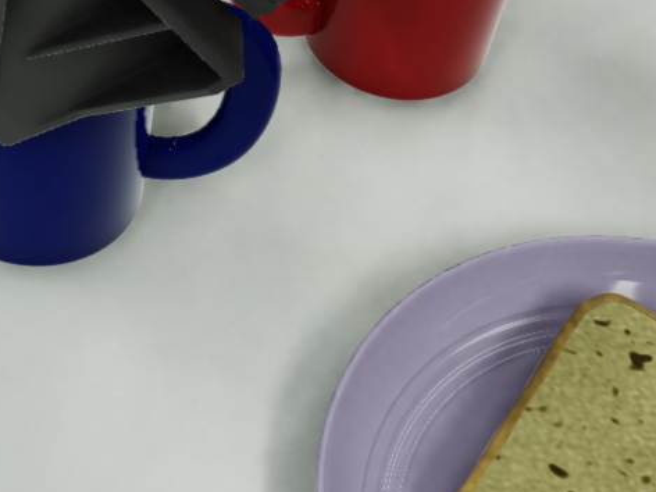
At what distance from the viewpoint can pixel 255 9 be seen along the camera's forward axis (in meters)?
0.366

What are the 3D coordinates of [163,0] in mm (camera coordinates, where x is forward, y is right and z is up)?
(350, -37, 55)

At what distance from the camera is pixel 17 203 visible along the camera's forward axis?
1.501 ft

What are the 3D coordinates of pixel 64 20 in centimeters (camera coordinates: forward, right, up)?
(37.6, -6.3, 5.4)

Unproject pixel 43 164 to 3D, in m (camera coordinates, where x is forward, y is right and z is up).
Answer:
(0.444, -0.081, 0.023)

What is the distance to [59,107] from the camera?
401 millimetres

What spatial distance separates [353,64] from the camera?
54.5 cm

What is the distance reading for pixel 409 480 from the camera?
451mm

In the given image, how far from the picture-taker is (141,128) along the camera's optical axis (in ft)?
1.516

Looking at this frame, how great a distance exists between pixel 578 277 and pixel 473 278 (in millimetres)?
37

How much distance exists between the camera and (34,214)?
46.2 cm

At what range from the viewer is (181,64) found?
382mm

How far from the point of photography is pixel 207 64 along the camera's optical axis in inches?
14.79
